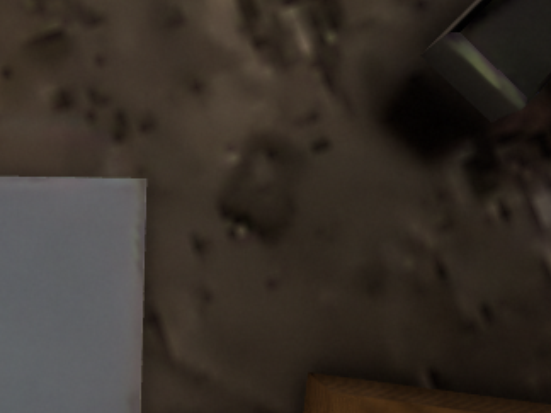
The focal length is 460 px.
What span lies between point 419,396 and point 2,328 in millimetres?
133

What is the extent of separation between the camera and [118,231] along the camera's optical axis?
14.7cm

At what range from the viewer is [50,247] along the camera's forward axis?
141mm

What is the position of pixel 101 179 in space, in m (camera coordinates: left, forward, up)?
(0.059, 0.148, 0.009)

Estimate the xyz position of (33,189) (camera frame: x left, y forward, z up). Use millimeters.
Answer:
(81, 142, 6)

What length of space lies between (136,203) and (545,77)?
136 mm

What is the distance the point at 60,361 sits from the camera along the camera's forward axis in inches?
5.40

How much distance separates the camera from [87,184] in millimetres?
146

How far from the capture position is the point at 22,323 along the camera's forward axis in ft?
0.445

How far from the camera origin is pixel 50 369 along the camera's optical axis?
136 mm

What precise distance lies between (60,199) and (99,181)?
0.048 ft

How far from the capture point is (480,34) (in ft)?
0.550

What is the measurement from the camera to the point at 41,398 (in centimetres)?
13.4

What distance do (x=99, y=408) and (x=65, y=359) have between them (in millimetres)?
20
